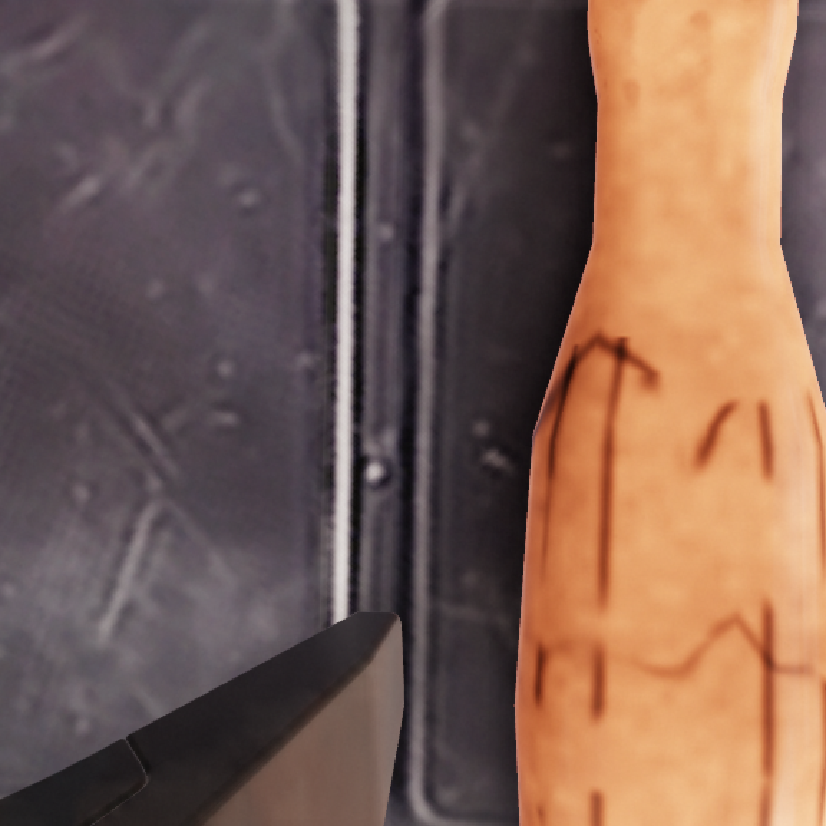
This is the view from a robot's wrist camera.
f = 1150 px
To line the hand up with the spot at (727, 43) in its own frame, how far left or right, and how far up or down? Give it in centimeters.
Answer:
It's 0.3 cm right and 5.7 cm up.
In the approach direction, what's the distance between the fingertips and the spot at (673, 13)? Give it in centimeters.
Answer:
About 0.6 cm.
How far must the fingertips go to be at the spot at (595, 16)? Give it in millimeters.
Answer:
That's about 61 mm.
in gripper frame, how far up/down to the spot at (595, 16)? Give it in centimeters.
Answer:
The gripper should go 6.0 cm up.
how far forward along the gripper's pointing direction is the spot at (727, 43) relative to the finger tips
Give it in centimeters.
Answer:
Around 0.6 cm to go.
